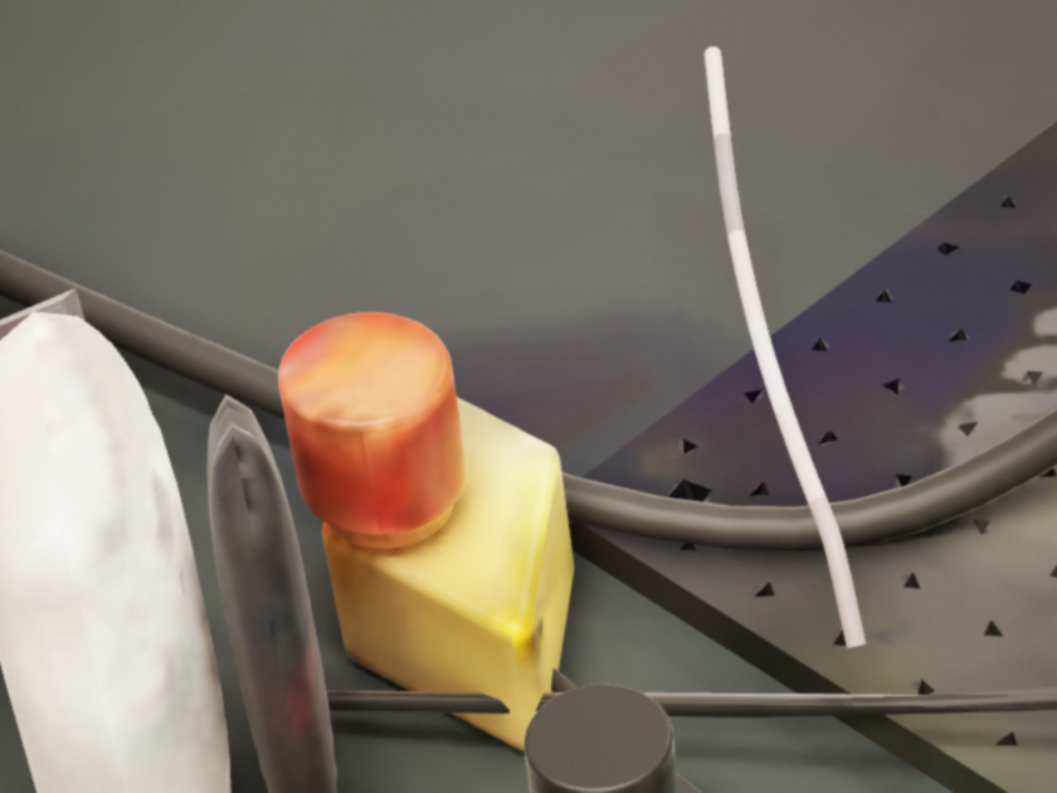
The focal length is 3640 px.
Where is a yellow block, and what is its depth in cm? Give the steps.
Location: (480, 606)
Endpoints: (397, 314), (480, 728)
Size in the image = √((480 - 397)² + (728 - 314)²) = 422 px
Physical size ≈ 10.3 cm
Distance from the camera = focal length × physical size / size in the image = 3640 × 10.3 / 422 = 88.8 cm
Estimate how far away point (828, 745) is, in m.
0.864
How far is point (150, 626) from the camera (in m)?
0.760
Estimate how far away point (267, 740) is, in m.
0.805
